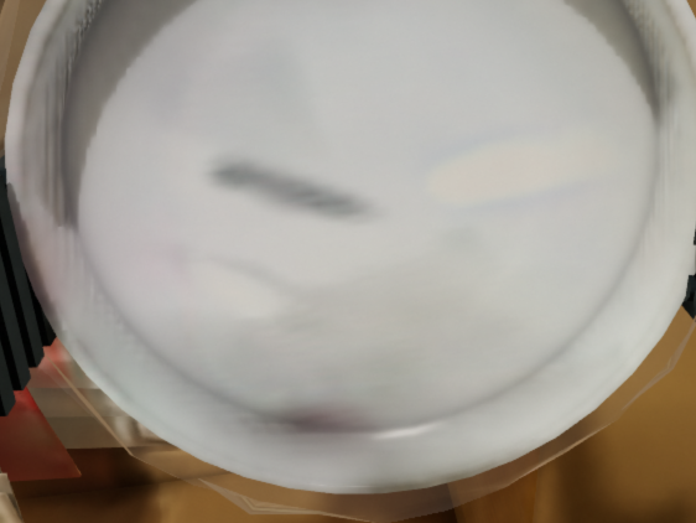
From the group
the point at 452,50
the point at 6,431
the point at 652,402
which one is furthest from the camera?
the point at 6,431

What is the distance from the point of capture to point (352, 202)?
8.8 centimetres

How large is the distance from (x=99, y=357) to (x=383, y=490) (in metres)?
0.034

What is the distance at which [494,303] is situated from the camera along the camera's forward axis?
94 millimetres

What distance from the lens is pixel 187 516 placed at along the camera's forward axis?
0.367 metres

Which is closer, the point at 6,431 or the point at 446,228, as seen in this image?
the point at 446,228

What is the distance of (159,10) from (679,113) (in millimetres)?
50

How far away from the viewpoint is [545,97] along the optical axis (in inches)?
3.31

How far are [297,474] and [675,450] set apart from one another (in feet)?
0.512

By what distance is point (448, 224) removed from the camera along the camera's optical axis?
0.090 metres

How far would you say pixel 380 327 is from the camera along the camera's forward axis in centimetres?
9.5

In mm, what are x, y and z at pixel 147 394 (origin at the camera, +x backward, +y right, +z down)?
(-90, -22, 15)

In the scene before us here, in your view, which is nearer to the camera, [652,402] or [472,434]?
[472,434]

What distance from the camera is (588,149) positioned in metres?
0.086

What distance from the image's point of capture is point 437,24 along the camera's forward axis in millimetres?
81

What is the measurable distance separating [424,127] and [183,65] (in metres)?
0.024

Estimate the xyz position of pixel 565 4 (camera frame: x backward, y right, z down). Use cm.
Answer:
(-8.0, 2.0, -2.4)

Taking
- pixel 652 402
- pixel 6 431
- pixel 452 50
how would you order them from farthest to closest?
pixel 6 431
pixel 652 402
pixel 452 50

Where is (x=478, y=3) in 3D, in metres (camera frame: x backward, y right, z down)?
(-0.080, 0.012, -0.024)

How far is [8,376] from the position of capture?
0.243ft

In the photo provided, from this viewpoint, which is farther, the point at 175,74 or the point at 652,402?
the point at 652,402

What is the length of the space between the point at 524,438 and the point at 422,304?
1.8 cm

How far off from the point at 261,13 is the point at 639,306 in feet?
0.159
